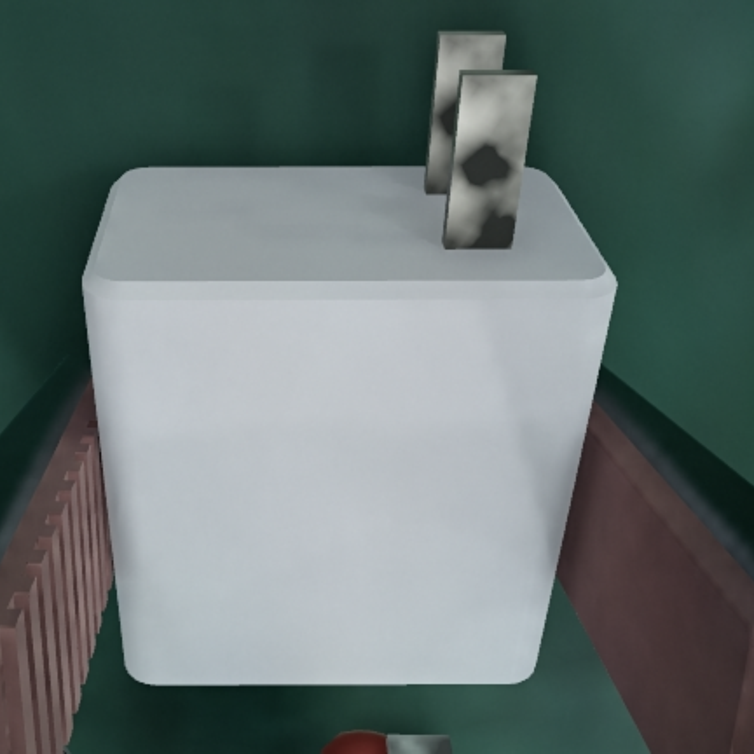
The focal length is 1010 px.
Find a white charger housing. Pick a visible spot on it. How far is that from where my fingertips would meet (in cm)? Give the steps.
Where the fingertips would meet: at (326, 430), depth ≈ 12.3 cm
White charger housing: at (404, 315), depth ≈ 8.8 cm
Forward = object depth - fingertip depth = 8.8 - 12.3 = -3.5 cm
Right of the fingertips ≈ 0.5 cm
Down from the fingertips ≈ -1.2 cm
Distance = √(forward² + right² + down²) = √((-3.5)² + 0.5² + (-1.2)²) = 3.7 cm
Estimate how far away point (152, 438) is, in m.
0.096
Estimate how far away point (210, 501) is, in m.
0.100
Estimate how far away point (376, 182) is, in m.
0.106
